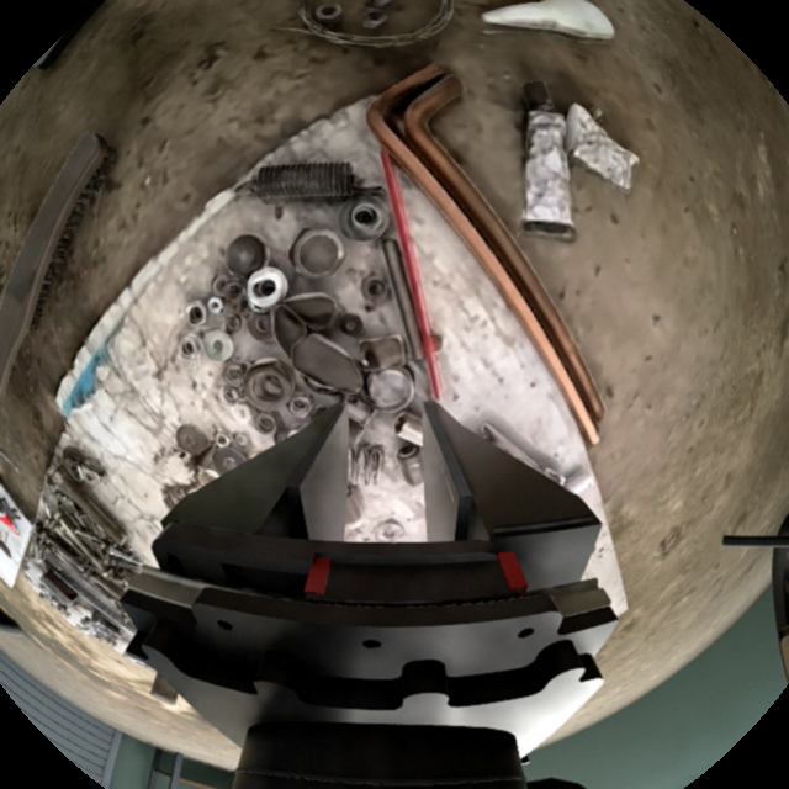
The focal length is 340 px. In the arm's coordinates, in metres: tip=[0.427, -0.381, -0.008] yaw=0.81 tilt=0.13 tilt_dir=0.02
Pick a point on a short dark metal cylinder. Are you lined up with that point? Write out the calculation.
Short dark metal cylinder: pixel (395, 351)
Spot straight below the gripper: (381, 393)
Offset right in the picture ≈ 0.007 m
Offset up in the picture ≈ 0.023 m
Picture right, in the arm's axes = (cos(yaw), sin(yaw)) = (cos(0.81), sin(0.81)) = (0.689, 0.724)
Picture up, in the arm's axes = (-sin(yaw), cos(yaw)) = (-0.724, 0.689)
Move = offset right × picture right + offset up × picture up = 0.007 × (0.689, 0.724) + 0.023 × (-0.724, 0.689) = (-0.012, 0.021) m
Goal = tip + move = (0.427, -0.381) + (-0.012, 0.021) = (0.415, -0.360) m
Length of the move = √((-0.012)² + 0.021²) = 0.024 m
Lined up (within 0.02 m)? 0.024 ≥ 0.02, so no
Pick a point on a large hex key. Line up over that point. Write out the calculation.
Large hex key: pixel (515, 303)
Spot straight below the gripper: (381, 393)
Offset right in the picture ≈ 0.067 m
Offset up in the picture ≈ 0.047 m
Picture right, in the arm's axes = (cos(yaw), sin(yaw)) = (cos(0.81), sin(0.81)) = (0.689, 0.724)
Picture up, in the arm's axes = (-sin(yaw), cos(yaw)) = (-0.724, 0.689)
Move = offset right × picture right + offset up × picture up = 0.067 × (0.689, 0.724) + 0.047 × (-0.724, 0.689) = (0.012, 0.081) m
Goal = tip + move = (0.427, -0.381) + (0.012, 0.081) = (0.439, -0.300) m
Length of the move = √(0.012² + 0.081²) = 0.082 m
Lined up already (within 0.02 m)? 0.082 ≥ 0.02, so no
